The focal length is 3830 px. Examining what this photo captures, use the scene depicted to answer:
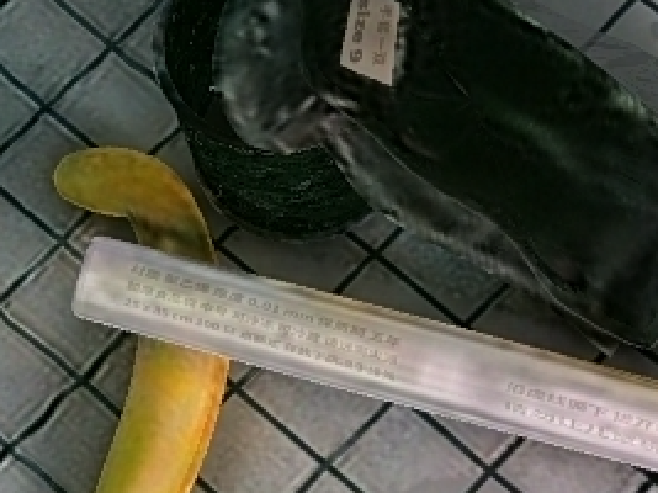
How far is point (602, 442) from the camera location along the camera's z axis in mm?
1421

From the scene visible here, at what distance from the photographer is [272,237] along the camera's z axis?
1499mm

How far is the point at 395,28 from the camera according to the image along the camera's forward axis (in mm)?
1400

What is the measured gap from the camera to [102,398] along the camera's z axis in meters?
1.477

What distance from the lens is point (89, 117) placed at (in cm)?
153.1

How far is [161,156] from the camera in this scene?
1.522 metres

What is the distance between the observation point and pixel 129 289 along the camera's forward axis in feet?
4.688

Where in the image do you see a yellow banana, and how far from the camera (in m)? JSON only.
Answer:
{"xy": [181, 395], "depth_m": 1.441}

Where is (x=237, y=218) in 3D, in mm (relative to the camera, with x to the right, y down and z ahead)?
(-36, -11, 1502)

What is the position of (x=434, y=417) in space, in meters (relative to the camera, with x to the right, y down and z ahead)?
(0.041, 0.066, 1.465)

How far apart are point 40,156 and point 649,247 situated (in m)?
0.247

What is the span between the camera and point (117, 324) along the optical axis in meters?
1.438
